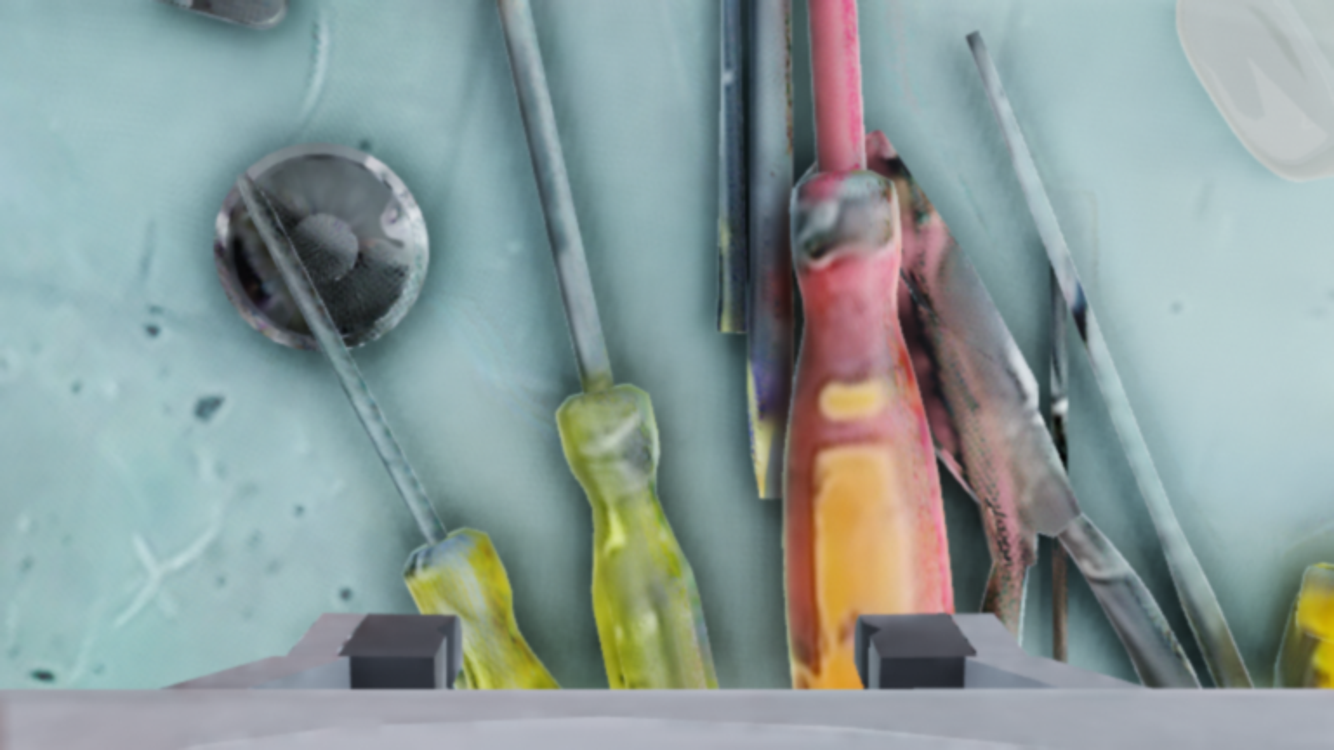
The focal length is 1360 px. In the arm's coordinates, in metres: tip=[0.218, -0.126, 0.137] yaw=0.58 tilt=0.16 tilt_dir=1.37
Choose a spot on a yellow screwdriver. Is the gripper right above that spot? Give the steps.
Yellow screwdriver: at (653, 639)
Spot straight below the gripper: (603, 557)
Gap right in the image ≈ 0.009 m
Gap up in the image ≈ -0.014 m
Image right, in the arm's axes = (cos(yaw), sin(yaw)) = (cos(0.58), sin(0.58)) = (0.836, 0.548)
Image up, in the arm's axes = (-sin(yaw), cos(yaw)) = (-0.548, 0.836)
Move = gap right · image right + gap up · image up = 0.009 · (0.836, 0.548) + (-0.014) · (-0.548, 0.836) = (0.015, -0.007) m
Goal = tip + move = (0.218, -0.126) + (0.015, -0.007) = (0.233, -0.133) m
Length of the move = √(0.015² + (-0.007)²) = 0.017 m
Lined up (within 0.02 m)? 0.017 < 0.02, so yes
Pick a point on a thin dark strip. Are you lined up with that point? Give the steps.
Thin dark strip: at (1058, 414)
Spot straight below the gripper: (603, 557)
Gap right in the image ≈ 0.089 m
Gap up in the image ≈ 0.024 m
Image right, in the arm's axes = (cos(yaw), sin(yaw)) = (cos(0.58), sin(0.58)) = (0.836, 0.548)
Image up, in the arm's axes = (-sin(yaw), cos(yaw)) = (-0.548, 0.836)
Move = gap right · image right + gap up · image up = 0.089 · (0.836, 0.548) + 0.024 · (-0.548, 0.836) = (0.061, 0.069) m
Goal = tip + move = (0.218, -0.126) + (0.061, 0.069) = (0.279, -0.057) m
Length of the move = √(0.061² + 0.069²) = 0.092 m
Lined up (within 0.02 m)? 0.092 ≥ 0.02, so no
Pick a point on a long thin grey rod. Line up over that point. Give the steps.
Long thin grey rod: at (1223, 671)
Spot straight below the gripper: (603, 557)
Gap right in the image ≈ 0.120 m
Gap up in the image ≈ -0.025 m
Image right, in the arm's axes = (cos(yaw), sin(yaw)) = (cos(0.58), sin(0.58)) = (0.836, 0.548)
Image up, in the arm's axes = (-sin(yaw), cos(yaw)) = (-0.548, 0.836)
Move = gap right · image right + gap up · image up = 0.120 · (0.836, 0.548) + (-0.025) · (-0.548, 0.836) = (0.114, 0.045) m
Goal = tip + move = (0.218, -0.126) + (0.114, 0.045) = (0.332, -0.081) m
Length of the move = √(0.114² + 0.045²) = 0.123 m
Lined up already (within 0.02 m)? 0.123 ≥ 0.02, so no
